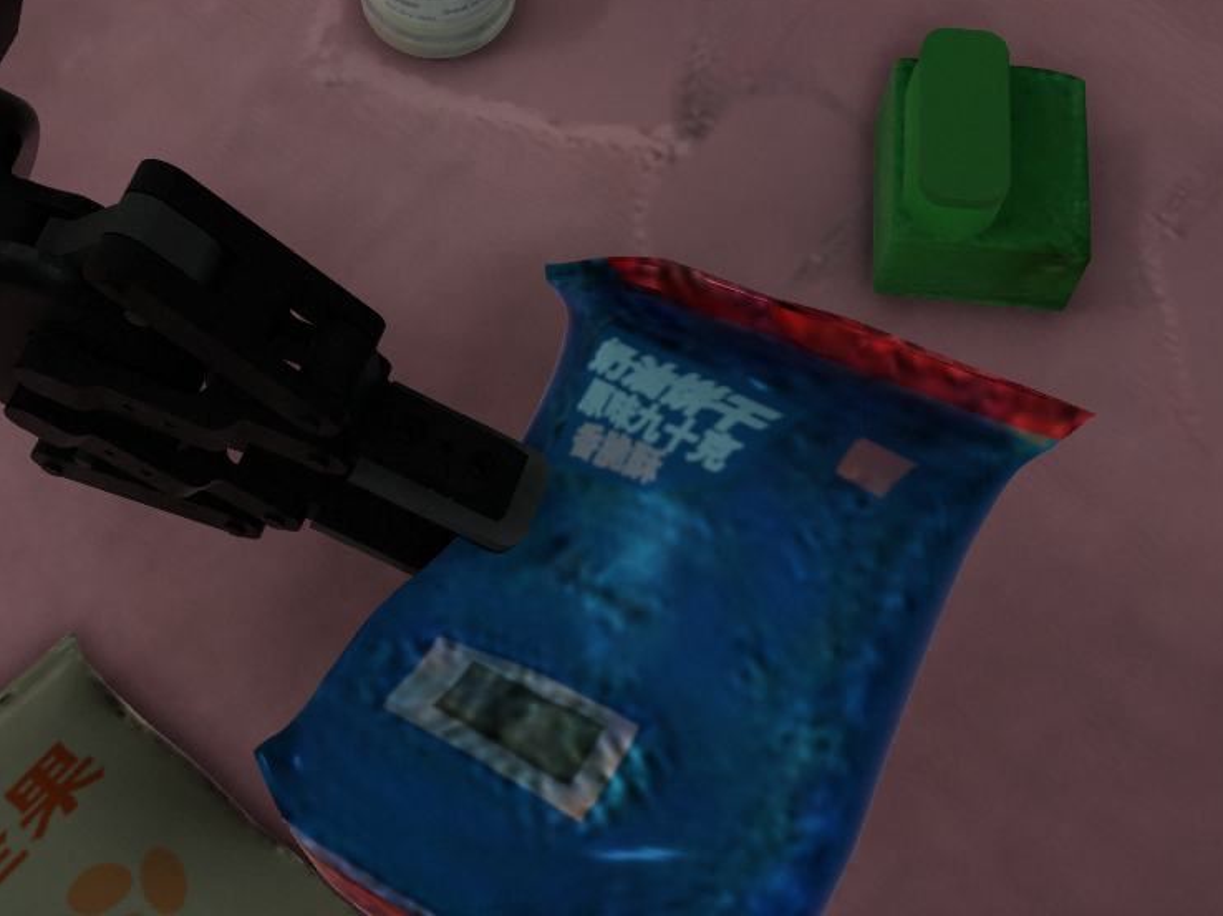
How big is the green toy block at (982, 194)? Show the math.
True size ≈ 8.6 cm
Edge pixels: (981, 303), (984, 31)
Size in the image = √((984 - 981)² + (303 - 31)²) = 272 px
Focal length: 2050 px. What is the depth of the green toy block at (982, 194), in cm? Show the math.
Distance from the camera = focal length × true size / size in the image = 2050 × 8.6 / 272 = 64.8 cm
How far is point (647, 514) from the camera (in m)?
0.414
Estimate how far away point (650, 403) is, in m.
0.424
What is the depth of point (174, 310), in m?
0.371
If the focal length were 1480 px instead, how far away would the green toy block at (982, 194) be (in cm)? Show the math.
Distance from the camera = focal length × true size / size in the image = 1480 × 8.6 / 272 = 46.8 cm
